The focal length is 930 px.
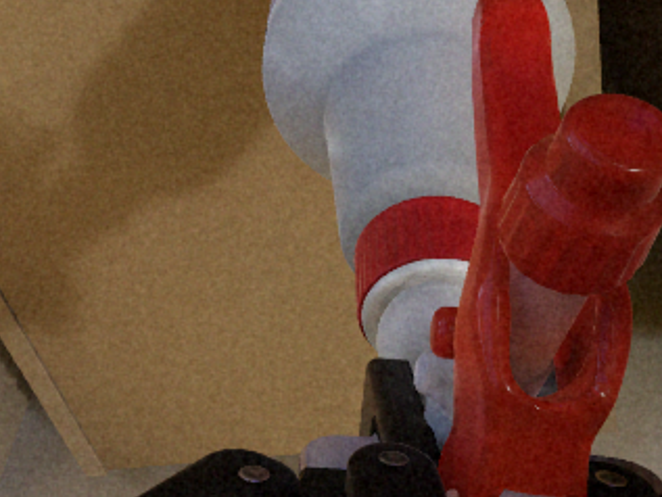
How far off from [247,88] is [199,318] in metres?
0.18

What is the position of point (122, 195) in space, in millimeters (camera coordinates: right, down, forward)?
(-123, -31, 536)

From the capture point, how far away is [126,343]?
2.022 feet

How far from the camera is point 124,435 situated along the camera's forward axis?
2.232ft

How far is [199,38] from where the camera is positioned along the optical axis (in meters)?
0.47

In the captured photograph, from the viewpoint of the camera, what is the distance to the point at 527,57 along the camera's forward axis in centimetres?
13.6

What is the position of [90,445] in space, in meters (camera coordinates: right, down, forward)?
(-0.182, 0.150, 0.686)

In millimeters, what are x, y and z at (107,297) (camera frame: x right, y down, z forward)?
(-145, 32, 589)

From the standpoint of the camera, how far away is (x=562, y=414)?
106 millimetres

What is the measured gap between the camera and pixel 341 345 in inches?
23.97

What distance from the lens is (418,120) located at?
0.667 feet

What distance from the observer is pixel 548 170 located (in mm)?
97

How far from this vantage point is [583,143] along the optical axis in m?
0.09
